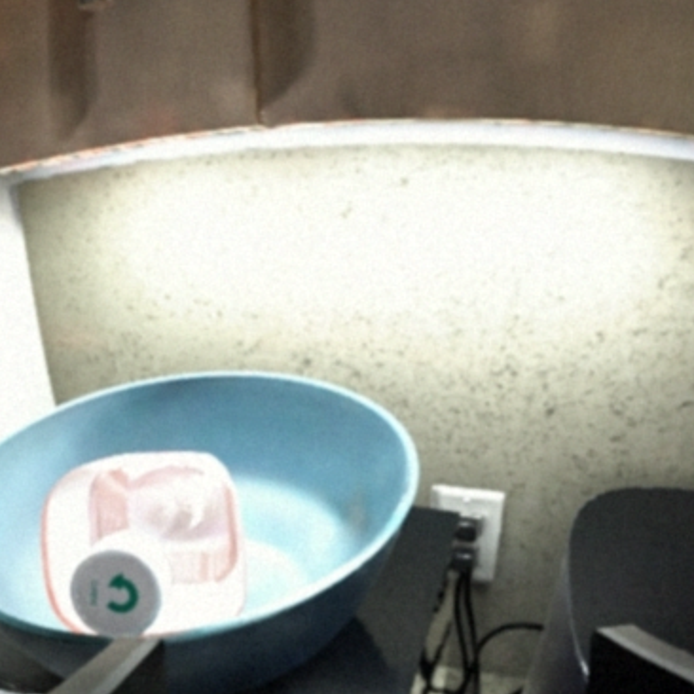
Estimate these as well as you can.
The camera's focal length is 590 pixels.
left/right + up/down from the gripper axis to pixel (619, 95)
Right: 80 mm, up: 149 mm
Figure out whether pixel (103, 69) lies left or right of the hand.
Left
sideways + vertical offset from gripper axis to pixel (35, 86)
Left: 135 mm, up: 198 mm
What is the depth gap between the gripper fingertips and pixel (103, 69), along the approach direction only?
77 mm
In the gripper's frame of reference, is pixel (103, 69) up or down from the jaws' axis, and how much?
Up: 192 mm
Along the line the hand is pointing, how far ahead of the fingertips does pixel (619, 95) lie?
35 mm
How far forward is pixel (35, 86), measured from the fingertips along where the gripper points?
87 mm
